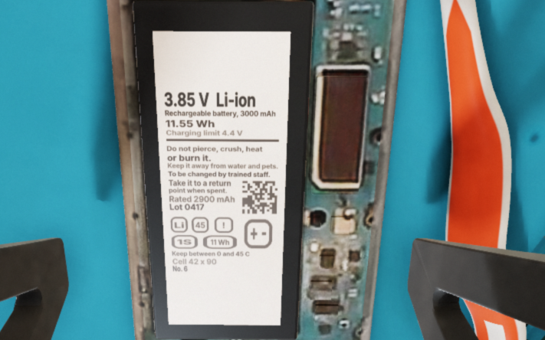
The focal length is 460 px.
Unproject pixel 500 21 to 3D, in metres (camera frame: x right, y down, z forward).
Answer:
(0.054, -0.035, 0.115)

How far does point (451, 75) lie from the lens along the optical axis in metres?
0.112

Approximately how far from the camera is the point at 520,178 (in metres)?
0.127

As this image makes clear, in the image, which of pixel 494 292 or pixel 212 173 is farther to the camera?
pixel 212 173

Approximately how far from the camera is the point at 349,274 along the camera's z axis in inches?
5.12

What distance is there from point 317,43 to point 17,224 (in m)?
0.093

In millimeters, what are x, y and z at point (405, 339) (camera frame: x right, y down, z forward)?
(40, 51, 141)

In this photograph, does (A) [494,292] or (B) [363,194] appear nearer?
(A) [494,292]

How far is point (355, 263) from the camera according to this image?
129 mm

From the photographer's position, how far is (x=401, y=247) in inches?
5.18

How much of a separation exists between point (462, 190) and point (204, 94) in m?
0.068

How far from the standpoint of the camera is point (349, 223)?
0.124 meters

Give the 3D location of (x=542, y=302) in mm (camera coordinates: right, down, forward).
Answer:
(38, 19, 69)

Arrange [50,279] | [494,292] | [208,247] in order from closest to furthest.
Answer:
1. [494,292]
2. [50,279]
3. [208,247]

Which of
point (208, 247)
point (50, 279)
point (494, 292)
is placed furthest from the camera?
point (208, 247)

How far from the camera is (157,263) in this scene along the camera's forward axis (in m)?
0.123

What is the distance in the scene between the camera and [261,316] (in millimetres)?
130

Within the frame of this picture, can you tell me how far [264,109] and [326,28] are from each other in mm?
24

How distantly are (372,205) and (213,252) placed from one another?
44 mm

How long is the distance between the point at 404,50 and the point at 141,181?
0.240 ft

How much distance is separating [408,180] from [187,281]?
65mm

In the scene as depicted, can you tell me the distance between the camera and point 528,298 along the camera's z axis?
2.81 inches
